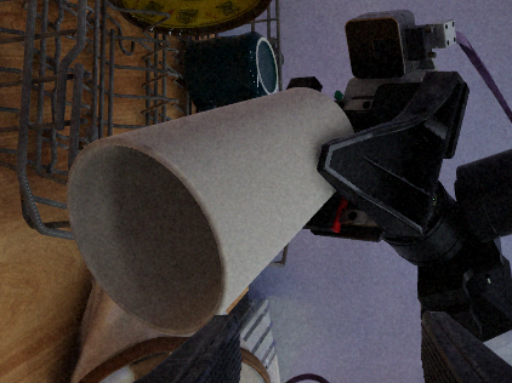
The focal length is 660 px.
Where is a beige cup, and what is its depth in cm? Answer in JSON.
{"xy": [138, 223], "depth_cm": 31.1}
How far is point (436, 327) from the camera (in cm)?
13.1
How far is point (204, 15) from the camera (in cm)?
69.7
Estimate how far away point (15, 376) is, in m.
0.456
